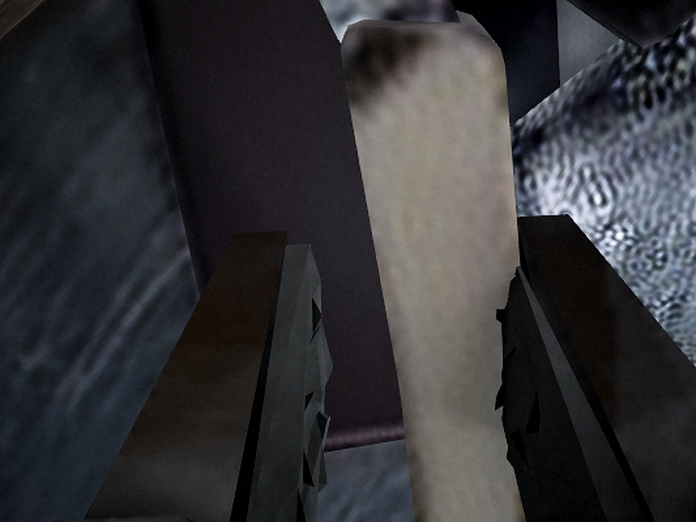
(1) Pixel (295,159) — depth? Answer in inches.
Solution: Approximately 6 inches.
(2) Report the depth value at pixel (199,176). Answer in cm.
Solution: Approximately 16 centimetres.
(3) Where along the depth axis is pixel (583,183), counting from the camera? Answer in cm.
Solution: Approximately 14 centimetres.
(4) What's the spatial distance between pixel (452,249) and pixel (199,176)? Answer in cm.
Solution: Approximately 10 centimetres.
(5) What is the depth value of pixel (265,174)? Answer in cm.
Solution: Approximately 16 centimetres.
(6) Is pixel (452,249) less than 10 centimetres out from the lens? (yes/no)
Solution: Yes.
